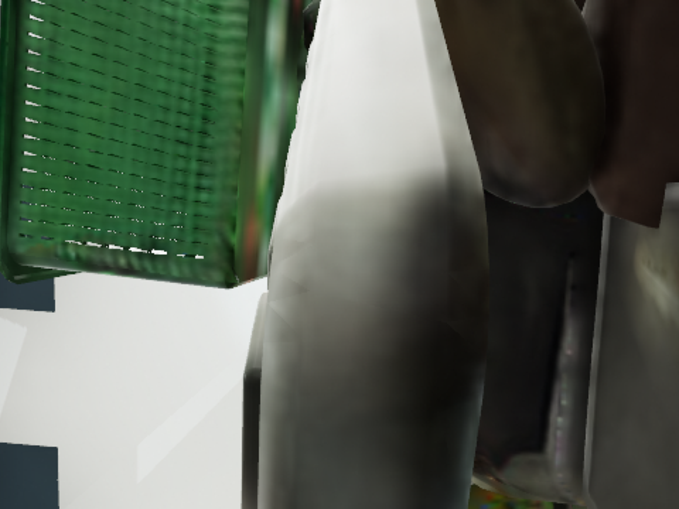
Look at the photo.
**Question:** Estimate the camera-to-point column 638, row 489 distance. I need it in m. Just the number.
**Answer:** 0.36

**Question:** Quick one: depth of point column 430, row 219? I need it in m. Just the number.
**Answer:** 0.06

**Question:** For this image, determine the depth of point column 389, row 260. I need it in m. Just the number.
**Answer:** 0.06

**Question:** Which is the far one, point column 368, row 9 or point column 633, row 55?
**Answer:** point column 633, row 55

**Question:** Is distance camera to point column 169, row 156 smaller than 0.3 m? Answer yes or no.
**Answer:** no

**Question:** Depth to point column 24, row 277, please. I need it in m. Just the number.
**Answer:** 0.43

